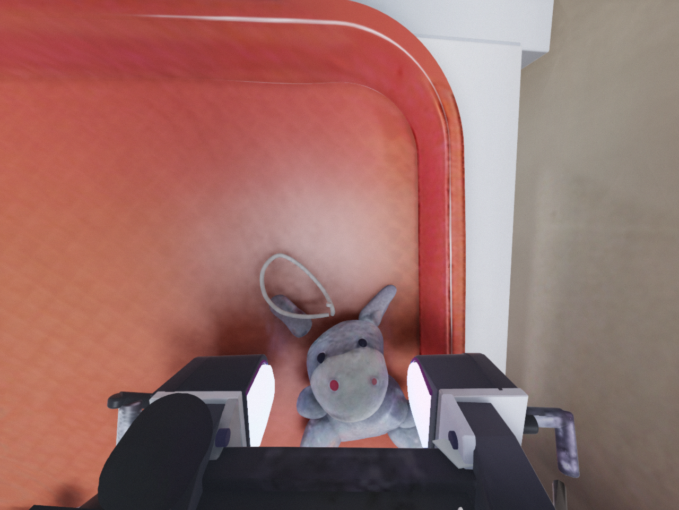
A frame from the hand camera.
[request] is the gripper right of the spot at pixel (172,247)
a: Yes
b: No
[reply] a
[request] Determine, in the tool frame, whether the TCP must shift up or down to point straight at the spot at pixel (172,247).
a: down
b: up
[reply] b
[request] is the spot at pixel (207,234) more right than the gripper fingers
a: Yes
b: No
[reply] b
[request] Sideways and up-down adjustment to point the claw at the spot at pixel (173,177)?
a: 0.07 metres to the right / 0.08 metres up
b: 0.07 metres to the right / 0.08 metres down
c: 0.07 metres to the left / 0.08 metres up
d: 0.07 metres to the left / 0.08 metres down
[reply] c
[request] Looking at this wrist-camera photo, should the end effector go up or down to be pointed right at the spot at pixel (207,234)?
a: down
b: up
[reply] b
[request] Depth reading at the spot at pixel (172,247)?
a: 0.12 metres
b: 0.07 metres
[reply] a
